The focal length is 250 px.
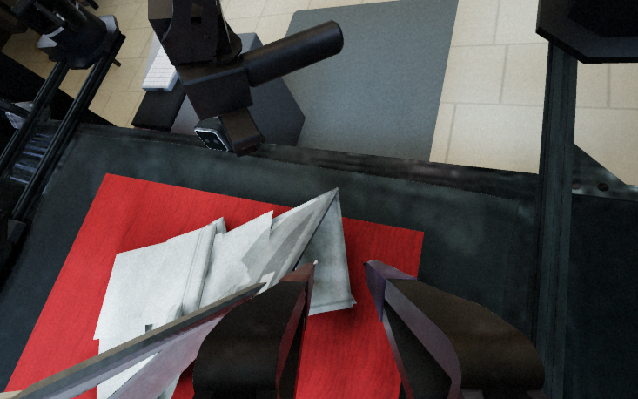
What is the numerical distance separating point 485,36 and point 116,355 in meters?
1.587

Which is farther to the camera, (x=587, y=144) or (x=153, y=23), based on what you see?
(x=587, y=144)

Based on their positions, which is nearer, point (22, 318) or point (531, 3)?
point (22, 318)

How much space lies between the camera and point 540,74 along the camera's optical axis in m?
1.034

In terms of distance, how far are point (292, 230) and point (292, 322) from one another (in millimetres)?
100

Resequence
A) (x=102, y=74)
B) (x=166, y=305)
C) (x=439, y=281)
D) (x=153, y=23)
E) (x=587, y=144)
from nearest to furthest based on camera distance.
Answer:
(x=153, y=23), (x=166, y=305), (x=439, y=281), (x=102, y=74), (x=587, y=144)

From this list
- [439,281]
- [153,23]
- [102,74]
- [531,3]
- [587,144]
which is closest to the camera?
[153,23]

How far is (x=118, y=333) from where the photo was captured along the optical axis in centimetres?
23.5

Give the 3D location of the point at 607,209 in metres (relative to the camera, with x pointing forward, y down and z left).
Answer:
(0.238, 0.010, -0.278)

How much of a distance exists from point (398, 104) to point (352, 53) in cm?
43.3

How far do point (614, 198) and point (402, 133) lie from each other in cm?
95.1

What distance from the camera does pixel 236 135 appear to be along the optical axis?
0.220 meters

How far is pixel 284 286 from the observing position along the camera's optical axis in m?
0.103

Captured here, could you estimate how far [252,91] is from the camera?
2.989ft

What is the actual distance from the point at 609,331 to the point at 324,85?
4.497ft

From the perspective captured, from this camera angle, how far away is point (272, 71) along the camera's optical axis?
0.218 m

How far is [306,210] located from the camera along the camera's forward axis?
188mm

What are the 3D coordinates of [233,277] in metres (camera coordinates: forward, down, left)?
(0.195, 0.061, 0.067)

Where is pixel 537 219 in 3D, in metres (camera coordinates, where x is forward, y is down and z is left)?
(0.248, 0.020, -0.218)

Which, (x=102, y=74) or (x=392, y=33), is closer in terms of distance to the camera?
(x=102, y=74)

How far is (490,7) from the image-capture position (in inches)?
47.13

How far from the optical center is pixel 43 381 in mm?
66

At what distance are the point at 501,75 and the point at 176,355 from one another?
1.429 meters
